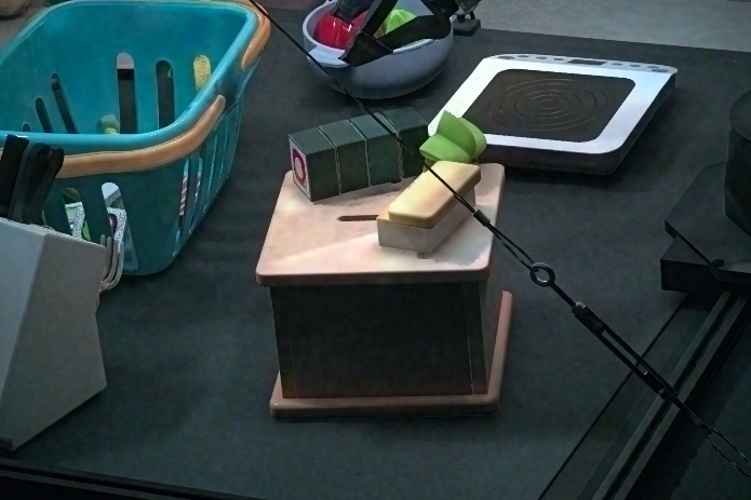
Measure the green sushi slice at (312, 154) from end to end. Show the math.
Actual size ≈ 4.9 cm
Edges: (310, 129), (318, 200)
Apparent size = √((318 − 310)² + (200 − 129)²) = 71 px
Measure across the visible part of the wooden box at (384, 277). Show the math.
Actual size ≈ 16.2 cm
Edges: (382, 183), (387, 417)
Apparent size = √((387 − 382)² + (417 − 183)²) = 234 px
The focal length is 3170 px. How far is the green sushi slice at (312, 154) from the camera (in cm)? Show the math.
Distance = focal length × actual size / apparent size = 3170 × 4.9 / 71 = 218.8 cm
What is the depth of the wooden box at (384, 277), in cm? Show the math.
Distance = focal length × actual size / apparent size = 3170 × 16.2 / 234 = 219.5 cm
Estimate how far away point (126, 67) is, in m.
2.572
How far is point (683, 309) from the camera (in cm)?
216.5
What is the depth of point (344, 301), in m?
2.037
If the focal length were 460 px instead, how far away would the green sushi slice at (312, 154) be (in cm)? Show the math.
Distance = focal length × actual size / apparent size = 460 × 4.9 / 71 = 31.7 cm
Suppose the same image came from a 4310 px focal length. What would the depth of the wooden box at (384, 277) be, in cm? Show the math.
Distance = focal length × actual size / apparent size = 4310 × 16.2 / 234 = 298.4 cm
